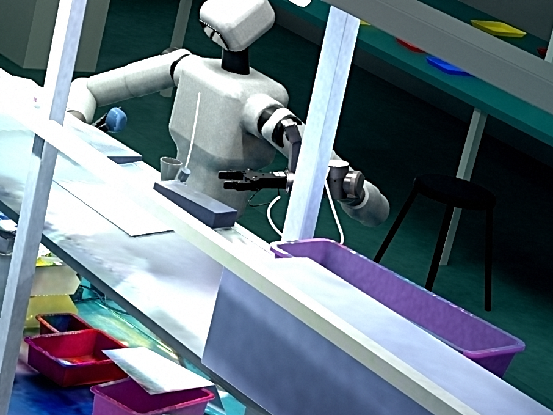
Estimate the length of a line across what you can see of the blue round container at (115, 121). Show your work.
Real size ~ 5.9 cm
Edges: (110, 131), (121, 110)
Size in the image = sqrt((121 - 110)**2 + (131 - 110)**2) = 24 px
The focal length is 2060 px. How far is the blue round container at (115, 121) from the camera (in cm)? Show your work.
Depth = focal length * real size / size in the image = 2060 * 5.9 / 24 = 506.4 cm
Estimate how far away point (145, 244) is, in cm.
397.5
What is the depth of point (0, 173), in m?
4.180
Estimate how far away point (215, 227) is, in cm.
415.1
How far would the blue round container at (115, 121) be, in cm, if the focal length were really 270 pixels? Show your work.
Depth = focal length * real size / size in the image = 270 * 5.9 / 24 = 66.4 cm
